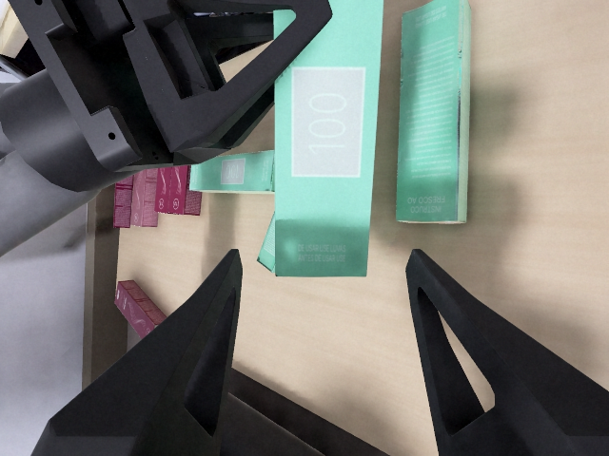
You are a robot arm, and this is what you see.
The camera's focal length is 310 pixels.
(1) distance from camera to the magenta box near 163,200?
a: 38 inches
b: 20 inches
Solution: b
(2) Which has the larger distance to the camera, the spot at pixel 357,300 or the green box near 436,125?
a: the green box near 436,125
b: the spot at pixel 357,300
Solution: b
(3) Distance from camera to the spot at pixel 29,231 minus distance to the spot at pixel 500,351: what is it?
a: 6 inches
b: 3 inches
Solution: b
(4) Roughly how far is the magenta box near 163,200 from the spot at pixel 600,233 in the actual scene?
a: 180 inches
b: 21 inches
c: 88 inches
d: 43 inches
Solution: b
(5) Next, the distance between the spot at pixel 537,119 and the green box near 436,125.
a: 1 inch
b: 3 inches
c: 2 inches
d: 5 inches
Solution: b
(6) Where along the depth axis is the spot at pixel 343,163, counting from the camera?
a: 6 inches
b: 3 inches
Solution: a
(7) Q: distance between the spot at pixel 500,351 and the spot at pixel 29,231?
a: 32 inches
b: 8 inches
c: 12 inches
d: 20 inches
Solution: b
(8) Which would the camera see as farther away: the spot at pixel 537,119 or the spot at pixel 546,402?
a: the spot at pixel 546,402
b: the spot at pixel 537,119
Solution: b
